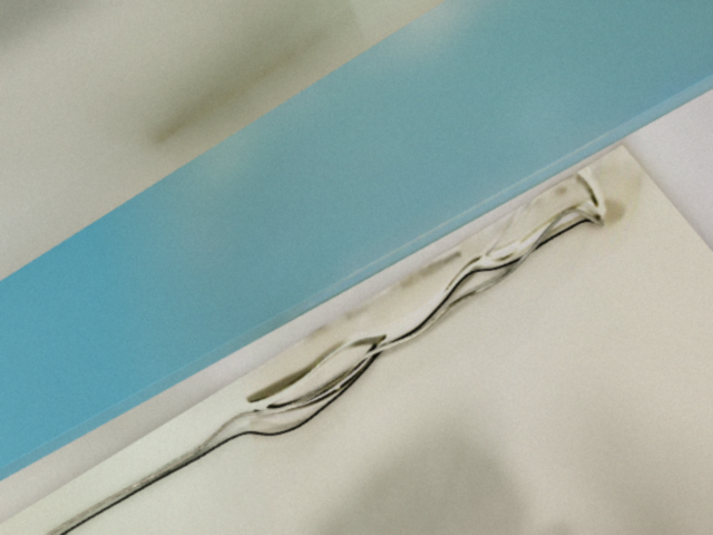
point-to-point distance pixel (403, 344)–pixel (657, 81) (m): 0.510
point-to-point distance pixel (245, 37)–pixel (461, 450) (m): 0.559
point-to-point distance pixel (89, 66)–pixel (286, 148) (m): 0.156
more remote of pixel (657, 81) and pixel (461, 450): pixel (461, 450)
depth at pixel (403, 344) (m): 0.917
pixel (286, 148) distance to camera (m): 0.552
